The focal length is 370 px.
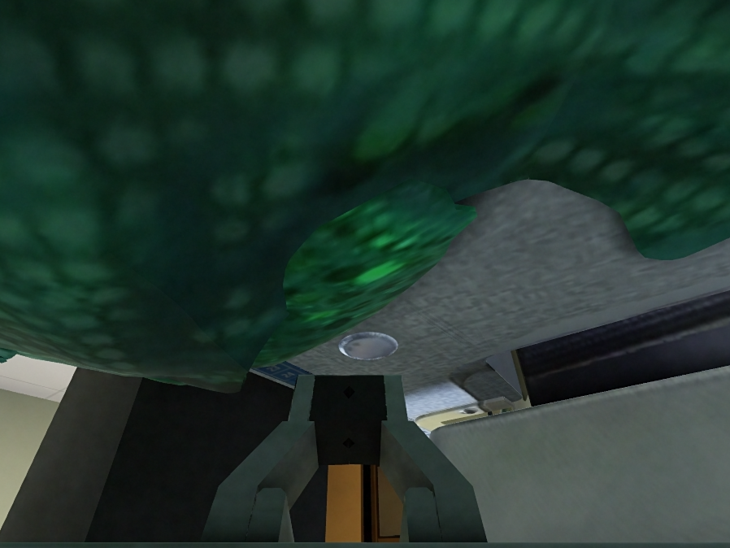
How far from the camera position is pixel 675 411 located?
0.124 meters

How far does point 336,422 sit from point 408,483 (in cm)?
2.1

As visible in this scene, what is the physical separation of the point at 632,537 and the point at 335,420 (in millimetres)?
103

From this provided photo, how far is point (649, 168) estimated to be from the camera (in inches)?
3.52

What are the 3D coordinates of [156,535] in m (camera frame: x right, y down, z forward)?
(-0.096, 0.120, 0.167)

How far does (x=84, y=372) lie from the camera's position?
0.864 ft

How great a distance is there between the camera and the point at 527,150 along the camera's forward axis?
0.273ft

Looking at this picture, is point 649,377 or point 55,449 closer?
point 649,377

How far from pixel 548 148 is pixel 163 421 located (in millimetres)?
206

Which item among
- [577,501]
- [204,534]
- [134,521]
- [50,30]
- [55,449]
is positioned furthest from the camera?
[55,449]

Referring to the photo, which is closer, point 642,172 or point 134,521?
point 642,172

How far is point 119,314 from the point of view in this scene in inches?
2.93

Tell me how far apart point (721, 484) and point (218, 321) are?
148 millimetres

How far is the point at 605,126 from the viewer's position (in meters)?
0.080

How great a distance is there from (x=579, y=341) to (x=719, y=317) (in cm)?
4.8

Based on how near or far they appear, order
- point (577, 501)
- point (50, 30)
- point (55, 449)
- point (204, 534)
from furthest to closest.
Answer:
point (55, 449) → point (577, 501) → point (204, 534) → point (50, 30)

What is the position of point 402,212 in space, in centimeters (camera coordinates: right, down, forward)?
(0.8, -1.3, 7.8)

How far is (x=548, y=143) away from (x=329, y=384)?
7.8 centimetres

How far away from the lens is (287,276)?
0.081m

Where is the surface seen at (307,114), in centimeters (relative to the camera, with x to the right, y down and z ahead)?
(-0.8, -2.3, 5.3)

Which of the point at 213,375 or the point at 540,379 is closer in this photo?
the point at 213,375

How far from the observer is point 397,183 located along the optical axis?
2.90 inches

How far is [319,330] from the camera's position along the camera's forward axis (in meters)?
0.108
